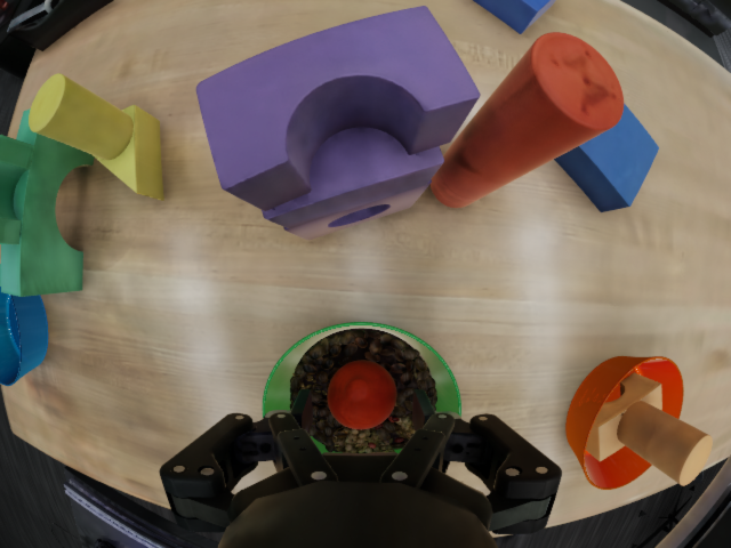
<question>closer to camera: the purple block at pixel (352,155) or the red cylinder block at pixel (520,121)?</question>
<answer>the red cylinder block</answer>
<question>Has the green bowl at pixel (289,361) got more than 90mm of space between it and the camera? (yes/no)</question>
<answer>yes</answer>
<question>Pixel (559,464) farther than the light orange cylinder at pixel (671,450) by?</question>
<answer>approx. 104mm</answer>
